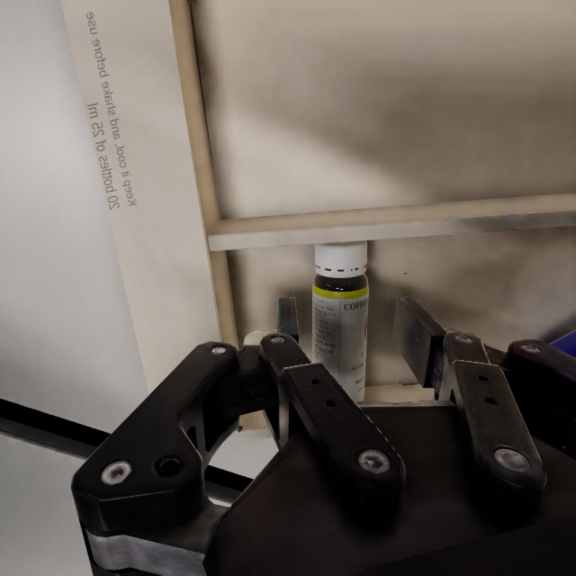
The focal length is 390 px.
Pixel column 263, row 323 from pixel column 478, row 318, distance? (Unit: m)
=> 0.103 meters
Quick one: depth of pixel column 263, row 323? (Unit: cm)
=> 18.2 centimeters
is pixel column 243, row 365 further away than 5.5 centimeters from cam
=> yes
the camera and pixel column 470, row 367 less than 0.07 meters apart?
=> no
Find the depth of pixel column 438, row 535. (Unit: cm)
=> 6.5 centimeters
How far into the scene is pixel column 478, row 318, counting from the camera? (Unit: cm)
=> 18.5 centimeters
